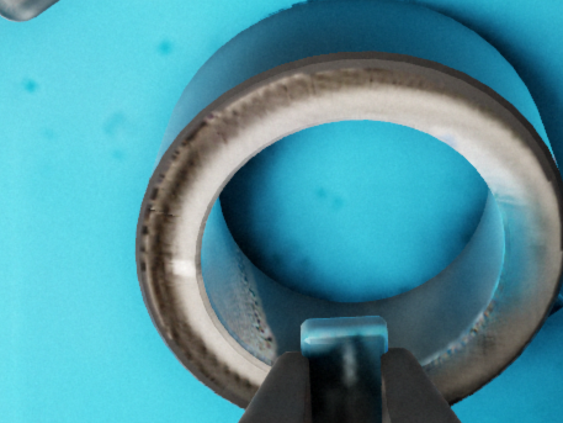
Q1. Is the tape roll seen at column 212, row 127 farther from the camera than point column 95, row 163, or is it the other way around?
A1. It would be point column 95, row 163.

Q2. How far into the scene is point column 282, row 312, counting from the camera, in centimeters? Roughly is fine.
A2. I'd say 14 centimeters.

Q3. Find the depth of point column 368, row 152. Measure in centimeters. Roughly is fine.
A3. The camera is 14 centimeters from point column 368, row 152.

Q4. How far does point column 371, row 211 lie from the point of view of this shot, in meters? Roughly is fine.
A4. That's 0.14 meters.

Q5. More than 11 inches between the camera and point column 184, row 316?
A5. No.

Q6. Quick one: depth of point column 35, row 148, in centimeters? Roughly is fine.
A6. That's 14 centimeters.

